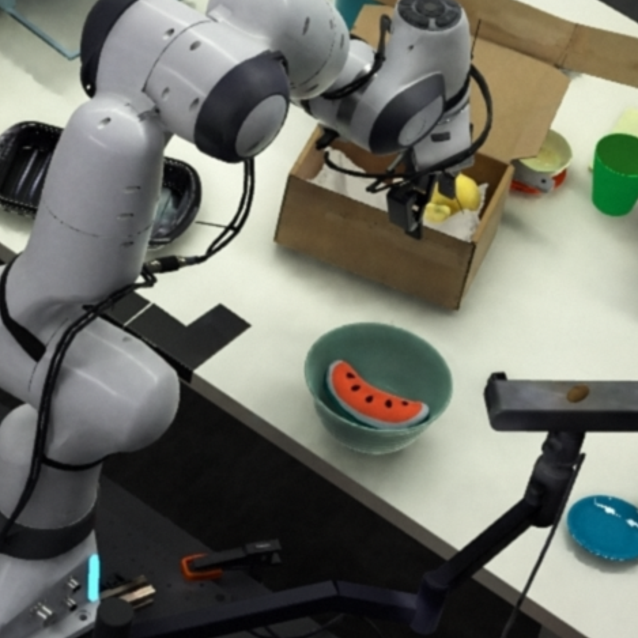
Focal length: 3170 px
the depth at the point at (399, 182) in m?

3.39

How much deeper does the green cup @ (620, 169) sit in the image than the point at (359, 142) in m?

0.58

Quick one: depth of the green bowl @ (427, 382) in m?

3.57

The point at (55, 380) and the point at (508, 304): which of them is farther from the lens?

point at (508, 304)

